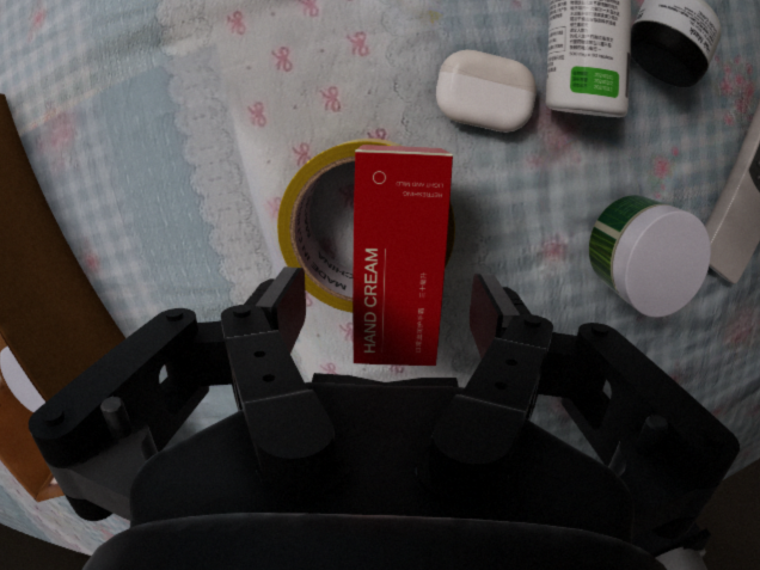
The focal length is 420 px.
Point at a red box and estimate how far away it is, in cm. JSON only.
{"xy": [381, 273], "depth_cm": 17.8}
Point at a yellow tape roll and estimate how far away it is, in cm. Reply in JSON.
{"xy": [337, 276], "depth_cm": 24.0}
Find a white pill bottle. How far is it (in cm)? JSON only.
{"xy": [574, 18], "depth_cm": 18.7}
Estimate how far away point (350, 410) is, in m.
0.072
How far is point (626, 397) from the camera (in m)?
0.079
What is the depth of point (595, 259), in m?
0.251
